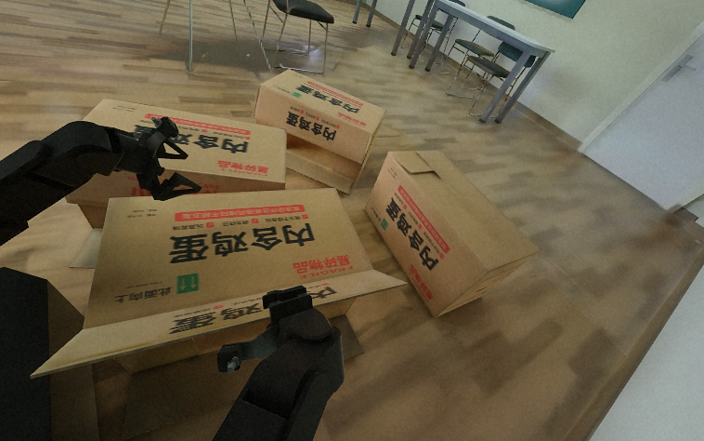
1. Which one is closer to the lens, the spot at pixel column 156, row 235 or the spot at pixel column 213, row 128, in this image?
the spot at pixel column 156, row 235
2. What's the distance from my viewpoint to the brown cardboard box at column 321, row 117?
around 1.306 m
3. What's the camera's distance to the spot at pixel column 674, row 366?
around 0.913 m
4. Judge whether the spot at pixel column 78, row 437 lies more than 0.22 m away from the camera.
yep
5. What distance is the spot at pixel column 565, row 265 from the camera at?
around 1.534 m
